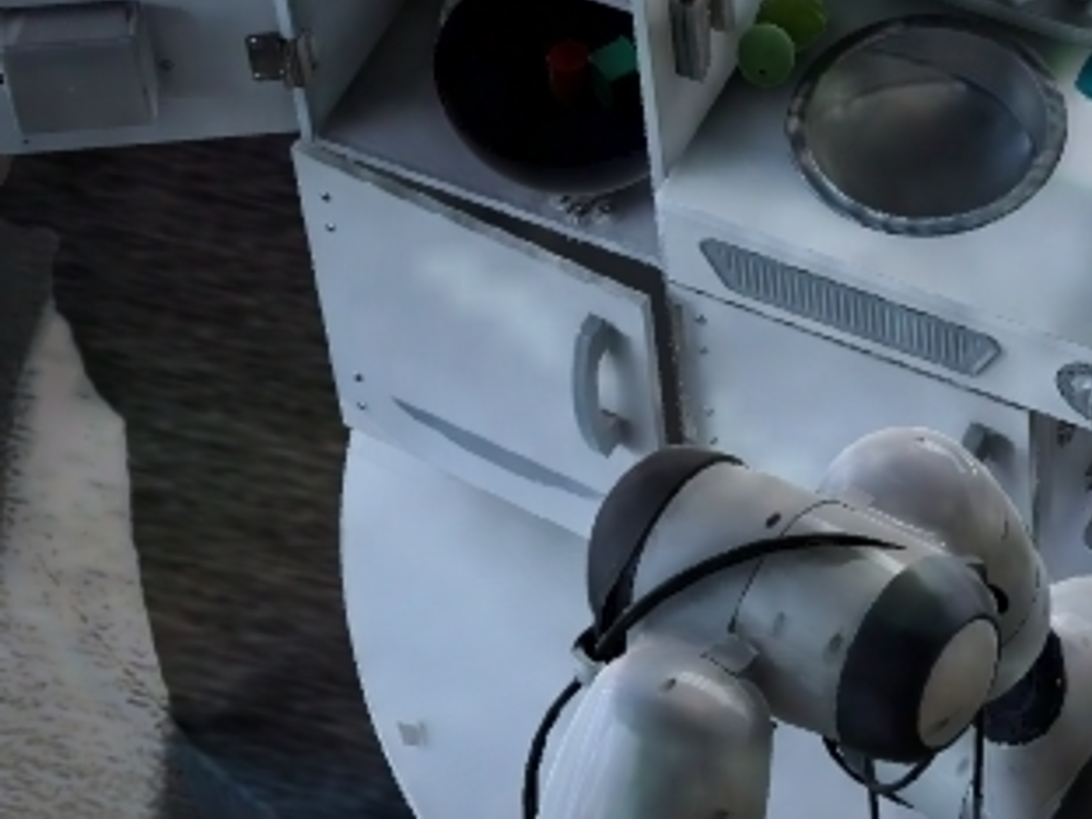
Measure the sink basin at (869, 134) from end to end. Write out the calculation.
Physical size ≈ 16.8 cm
Endpoints: (784, 126), (1067, 126)
Size in the image = 1067 - 784 = 283 px
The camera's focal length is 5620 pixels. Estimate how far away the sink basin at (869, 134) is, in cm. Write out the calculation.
Depth = focal length · physical size / size in the image = 5620 · 16.8 / 283 = 333.6 cm
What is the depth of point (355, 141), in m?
3.432
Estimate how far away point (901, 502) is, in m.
2.824
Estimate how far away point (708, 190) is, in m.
3.300
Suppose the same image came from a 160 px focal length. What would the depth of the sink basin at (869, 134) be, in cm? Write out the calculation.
Depth = focal length · physical size / size in the image = 160 · 16.8 / 283 = 9.5 cm
